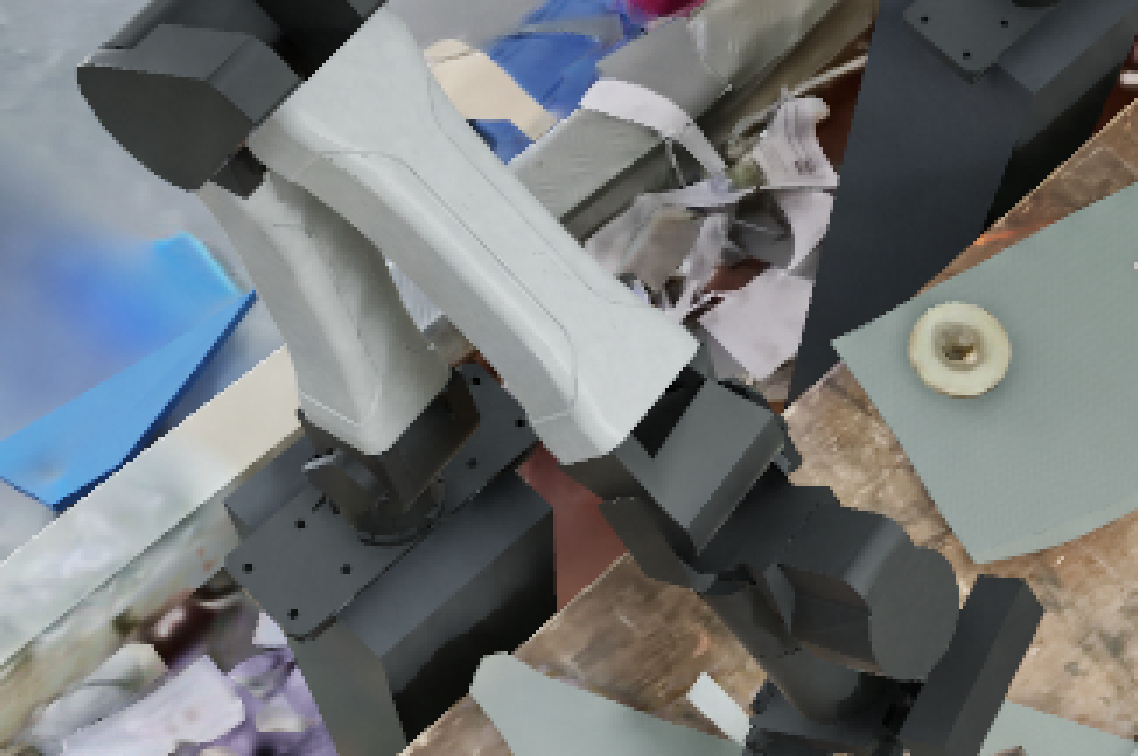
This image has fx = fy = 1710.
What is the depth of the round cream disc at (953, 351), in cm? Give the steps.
Actual span ~ 6.6 cm
Opposite edges: (910, 351), (1011, 351)
Span in the image = 1011 - 910 = 101 px
Depth = focal length * actual span / span in the image = 1710 * 6.6 / 101 = 111.7 cm
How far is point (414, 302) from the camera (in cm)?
188.0
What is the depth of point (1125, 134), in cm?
118.3
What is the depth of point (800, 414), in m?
1.083
